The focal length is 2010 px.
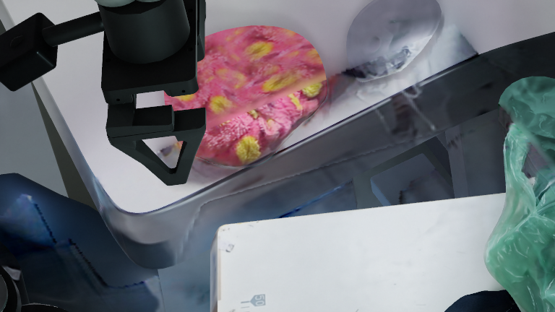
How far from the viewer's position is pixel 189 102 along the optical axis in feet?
5.458

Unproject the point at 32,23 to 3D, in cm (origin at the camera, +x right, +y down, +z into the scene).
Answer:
(-16.9, -9.2, 138.7)

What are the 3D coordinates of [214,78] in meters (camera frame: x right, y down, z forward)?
(-0.052, -0.064, 1.662)

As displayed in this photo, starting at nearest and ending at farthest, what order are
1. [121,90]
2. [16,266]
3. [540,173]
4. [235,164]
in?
[121,90], [540,173], [235,164], [16,266]

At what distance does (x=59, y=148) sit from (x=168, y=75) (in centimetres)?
115.6

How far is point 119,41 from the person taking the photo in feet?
4.456

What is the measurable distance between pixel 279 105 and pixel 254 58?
60mm

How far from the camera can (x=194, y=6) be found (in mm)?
1399

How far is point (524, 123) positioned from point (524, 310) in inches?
5.84

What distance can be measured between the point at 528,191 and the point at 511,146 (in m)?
0.042

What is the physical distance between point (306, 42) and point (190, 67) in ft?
1.195

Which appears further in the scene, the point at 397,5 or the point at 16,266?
the point at 16,266

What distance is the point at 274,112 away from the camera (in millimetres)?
1629

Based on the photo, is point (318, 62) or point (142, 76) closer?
point (142, 76)

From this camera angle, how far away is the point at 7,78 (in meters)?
1.382

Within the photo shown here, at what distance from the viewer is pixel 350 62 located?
1696mm

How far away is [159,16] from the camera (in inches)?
52.80

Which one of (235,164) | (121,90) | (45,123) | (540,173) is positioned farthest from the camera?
(45,123)

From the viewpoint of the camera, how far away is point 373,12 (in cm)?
172.5

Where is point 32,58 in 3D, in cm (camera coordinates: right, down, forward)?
(-16.8, -6.6, 137.0)

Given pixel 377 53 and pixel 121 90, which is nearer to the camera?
pixel 121 90

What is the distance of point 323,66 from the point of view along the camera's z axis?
169.0 cm

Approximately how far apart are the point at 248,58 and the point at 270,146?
0.088 meters
